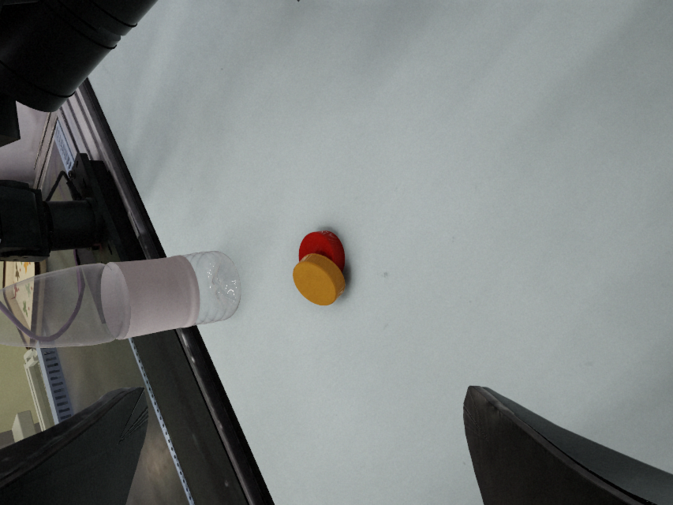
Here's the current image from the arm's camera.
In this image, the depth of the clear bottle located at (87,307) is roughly 39.0cm.
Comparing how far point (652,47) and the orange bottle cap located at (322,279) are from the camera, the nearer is point (652,47).
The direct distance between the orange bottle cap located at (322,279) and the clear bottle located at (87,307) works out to 17.8cm.
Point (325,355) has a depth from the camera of 41.6cm.
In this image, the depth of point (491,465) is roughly 12.4cm.
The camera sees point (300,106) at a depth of 41.2cm.
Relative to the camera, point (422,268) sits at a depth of 34.2cm.
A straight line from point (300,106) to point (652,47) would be 23.9cm long.
